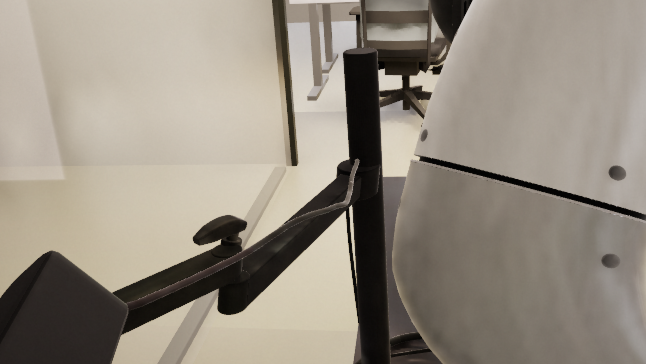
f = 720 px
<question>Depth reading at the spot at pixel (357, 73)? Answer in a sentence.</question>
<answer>Seen from the camera, the spot at pixel (357, 73) lies at a depth of 71.0 centimetres.</answer>
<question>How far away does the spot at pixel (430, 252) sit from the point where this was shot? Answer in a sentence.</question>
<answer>Looking through the camera, the spot at pixel (430, 252) is about 29.6 centimetres away.</answer>
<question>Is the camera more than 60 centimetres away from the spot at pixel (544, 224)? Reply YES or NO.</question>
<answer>NO</answer>
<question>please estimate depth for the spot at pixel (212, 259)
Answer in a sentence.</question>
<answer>Measured from the camera, the spot at pixel (212, 259) is 52.8 centimetres away.</answer>
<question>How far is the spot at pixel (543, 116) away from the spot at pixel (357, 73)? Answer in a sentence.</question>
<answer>The straight-line distance between the spot at pixel (543, 116) and the spot at pixel (357, 73) is 44.6 centimetres.</answer>
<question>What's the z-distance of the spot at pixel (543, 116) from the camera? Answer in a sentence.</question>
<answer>The spot at pixel (543, 116) is at a depth of 27.5 centimetres.</answer>
